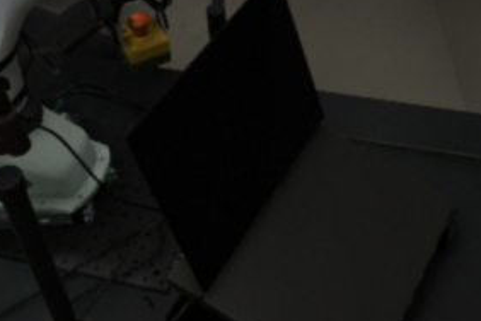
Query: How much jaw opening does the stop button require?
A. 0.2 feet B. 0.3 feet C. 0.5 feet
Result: B
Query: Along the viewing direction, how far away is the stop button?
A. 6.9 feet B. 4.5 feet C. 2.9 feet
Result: B
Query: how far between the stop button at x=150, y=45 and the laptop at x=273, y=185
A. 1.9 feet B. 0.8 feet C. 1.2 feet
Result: C
